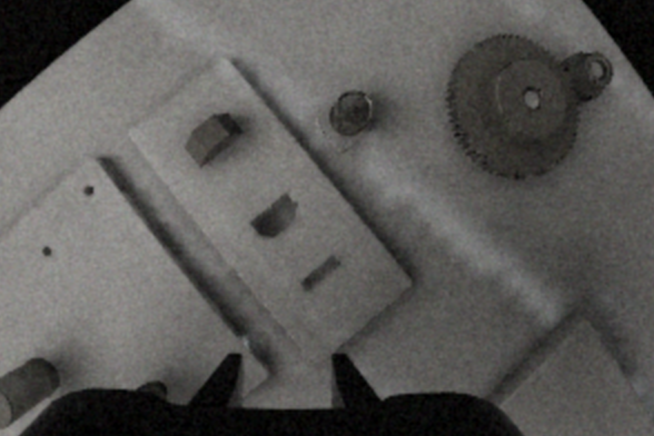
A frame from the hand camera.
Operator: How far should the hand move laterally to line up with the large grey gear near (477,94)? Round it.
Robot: From here, 8 cm to the right.
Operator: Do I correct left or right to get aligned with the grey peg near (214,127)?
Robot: The grey peg near (214,127)? left.
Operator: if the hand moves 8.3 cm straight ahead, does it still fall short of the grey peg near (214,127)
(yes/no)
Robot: no
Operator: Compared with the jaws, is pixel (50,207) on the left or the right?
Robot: Looks like left.
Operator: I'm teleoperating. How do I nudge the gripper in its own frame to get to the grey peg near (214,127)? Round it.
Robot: Move the gripper 3 cm to the left, 6 cm up and 6 cm forward.
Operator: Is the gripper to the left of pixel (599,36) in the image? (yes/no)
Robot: yes
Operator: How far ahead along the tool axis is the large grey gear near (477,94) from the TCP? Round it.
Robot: 8 cm in the pointing direction.
